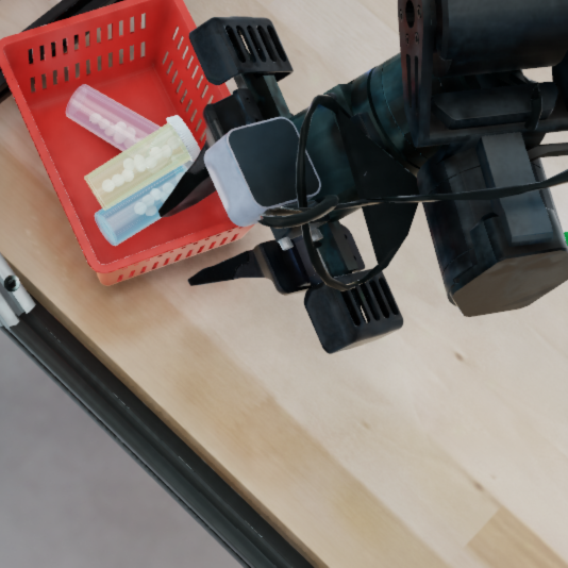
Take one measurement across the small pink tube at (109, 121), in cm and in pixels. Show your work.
Physical size ≈ 2.2 cm
Opposite edges: (101, 137), (120, 104)
Size in pixels = sqrt((120 - 101)^2 + (137 - 104)^2) = 38 px
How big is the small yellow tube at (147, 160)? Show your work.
Physical size ≈ 5.7 cm
Opposite edges: (93, 194), (180, 140)
Size in pixels = sqrt((180 - 93)^2 + (194 - 140)^2) = 102 px
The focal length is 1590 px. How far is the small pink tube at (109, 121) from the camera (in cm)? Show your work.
Distance = focal length * physical size / size in pixels = 1590 * 2.2 / 38 = 92.1 cm
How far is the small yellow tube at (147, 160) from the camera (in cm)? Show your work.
Distance = focal length * physical size / size in pixels = 1590 * 5.7 / 102 = 88.9 cm
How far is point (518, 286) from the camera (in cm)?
71.3
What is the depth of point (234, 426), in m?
0.864
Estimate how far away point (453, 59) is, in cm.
67.1
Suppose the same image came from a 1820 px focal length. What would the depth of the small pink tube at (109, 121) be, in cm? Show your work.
Distance = focal length * physical size / size in pixels = 1820 * 2.2 / 38 = 105.4 cm
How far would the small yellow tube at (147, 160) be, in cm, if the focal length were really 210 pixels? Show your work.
Distance = focal length * physical size / size in pixels = 210 * 5.7 / 102 = 11.7 cm
